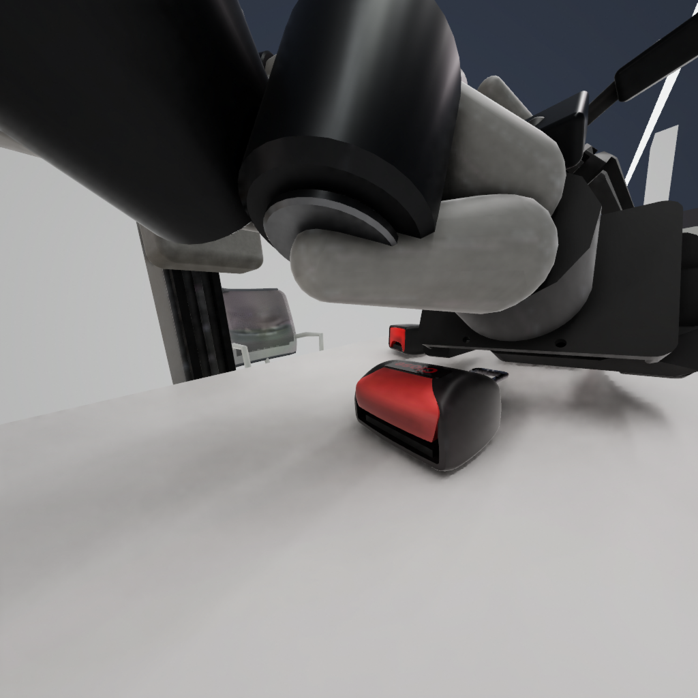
Pixel x=129, y=205 to the black buckle tongue clip @ x=416, y=422, how far? Answer: Approximately 0.108 meters.
What's farther from the viewpoint: pixel x=138, y=225 or the black buckle tongue clip @ x=416, y=422? Answer: Pixel x=138, y=225.
Could you tell me how far apart pixel x=581, y=170 and pixel x=210, y=192 really are? Answer: Approximately 0.331 meters.
distance camera pixel x=175, y=378 Answer: Approximately 0.505 meters.
Give me the range from the camera to pixel x=410, y=241. Answer: Approximately 0.061 meters.
Find the depth of pixel x=210, y=192. Answer: Approximately 0.065 meters.
quick q: pixel x=581, y=170 farther from cam than pixel x=129, y=205? True or false? Answer: True.
